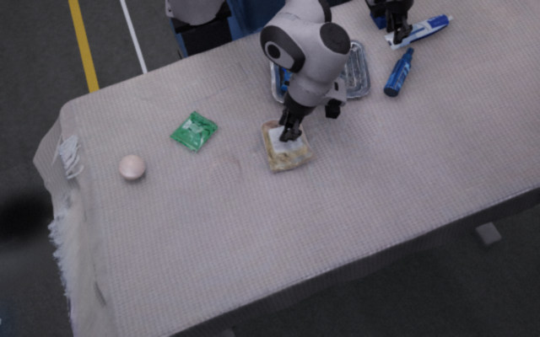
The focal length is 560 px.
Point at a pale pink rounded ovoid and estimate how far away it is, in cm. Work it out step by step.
Pixel: (129, 164)
Opposite edges: (119, 167), (144, 167)
Size in pixels = 144 - 119 = 25 px
True size ≈ 6.2 cm
Depth = focal length * true size / size in pixels = 560 * 6.2 / 25 = 138.9 cm
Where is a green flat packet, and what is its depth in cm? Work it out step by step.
Pixel: (192, 131)
Opposite edges: (183, 143), (206, 118)
Size in pixels = sqrt((206 - 183)^2 + (143 - 118)^2) = 34 px
True size ≈ 9.3 cm
Depth = focal length * true size / size in pixels = 560 * 9.3 / 34 = 153.2 cm
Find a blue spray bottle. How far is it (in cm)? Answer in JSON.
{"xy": [389, 88], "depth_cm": 143.3}
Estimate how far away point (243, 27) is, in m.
1.781
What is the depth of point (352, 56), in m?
1.532
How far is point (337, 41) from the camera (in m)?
1.078
